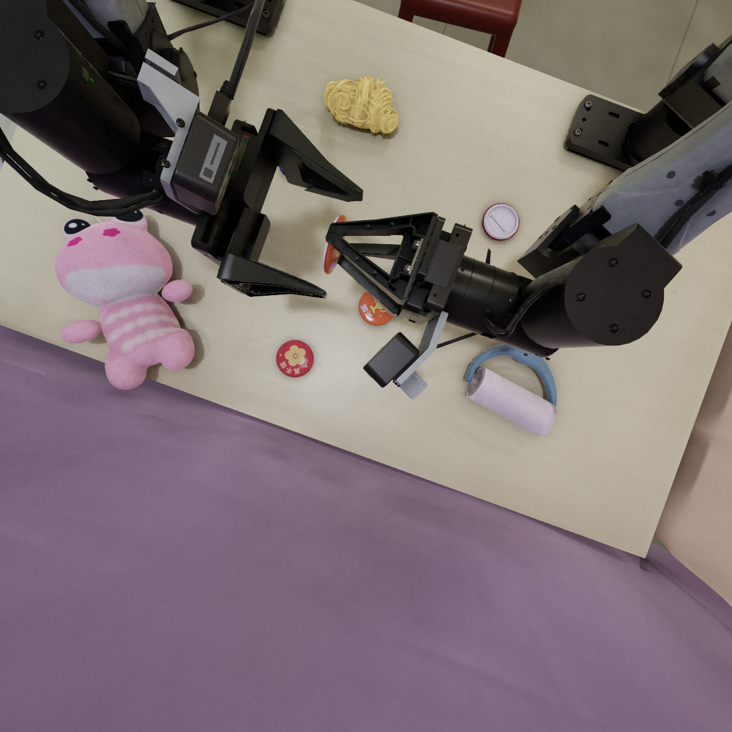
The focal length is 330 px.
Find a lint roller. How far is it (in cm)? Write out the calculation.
Position in the image: (492, 384)
Edges: (473, 360), (556, 405)
Apparent size = √((556 - 473)² + (405 - 360)²) = 94 px
Physical size ≈ 12.2 cm
Depth = focal length · physical size / apparent size = 330 · 12.2 / 94 = 42.8 cm
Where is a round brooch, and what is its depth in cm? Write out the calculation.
Position in the image: (299, 361)
Edges: (276, 358), (313, 358)
Apparent size = 313 - 276 = 37 px
Physical size ≈ 5.0 cm
Depth = focal length · physical size / apparent size = 330 · 5.0 / 37 = 44.6 cm
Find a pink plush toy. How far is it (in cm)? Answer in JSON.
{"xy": [138, 267], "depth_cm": 38.9}
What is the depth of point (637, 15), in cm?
120.6
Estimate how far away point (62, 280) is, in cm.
37.6
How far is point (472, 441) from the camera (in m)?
0.458
